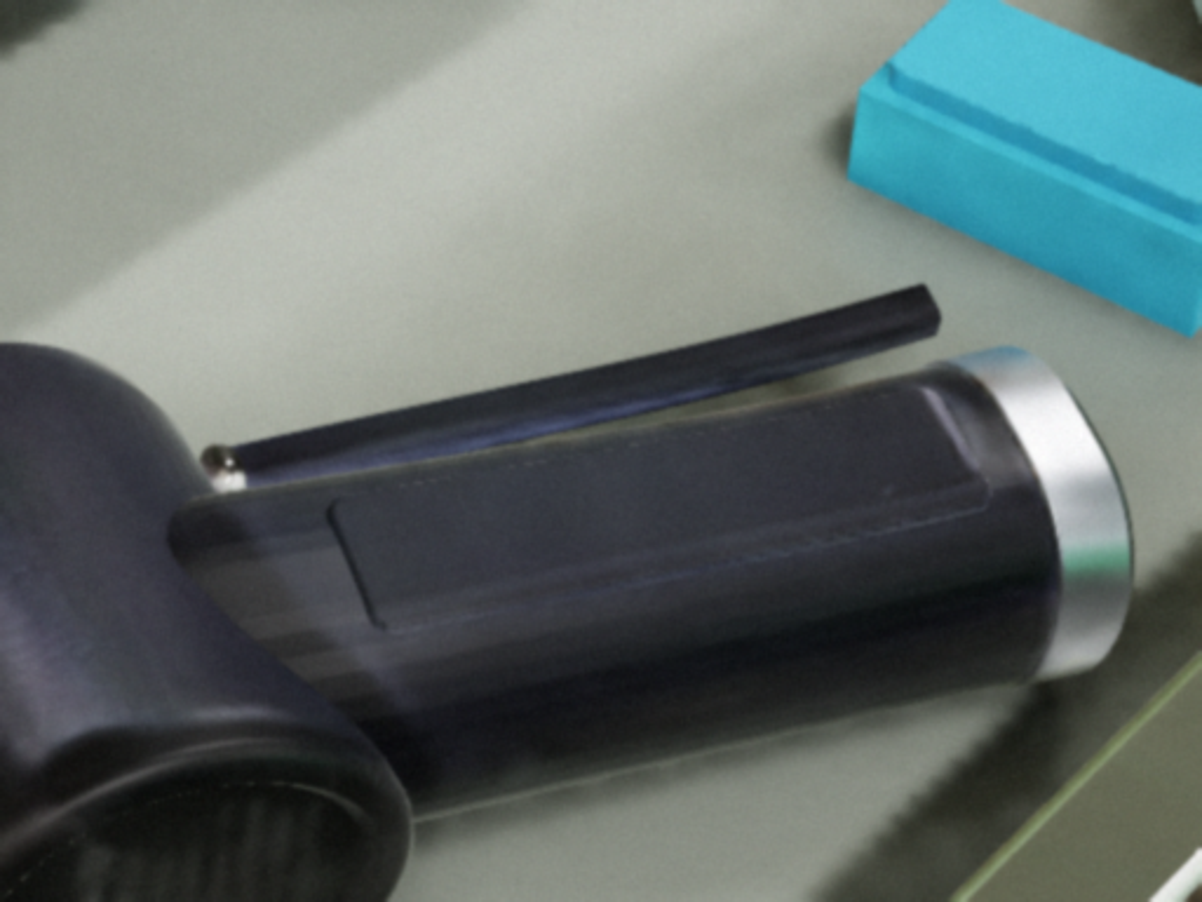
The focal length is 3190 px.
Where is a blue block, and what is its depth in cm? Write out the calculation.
Pixel: (1113, 165)
Opposite edges: (1009, 253), (1104, 47)
Apparent size = √((1104 − 1009)² + (253 − 47)²) = 227 px
True size ≈ 3.7 cm
Depth = focal length × true size ÷ apparent size = 3190 × 3.7 ÷ 227 = 52.0 cm
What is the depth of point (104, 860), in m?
0.369
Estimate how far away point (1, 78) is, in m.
0.536
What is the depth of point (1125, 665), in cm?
45.6
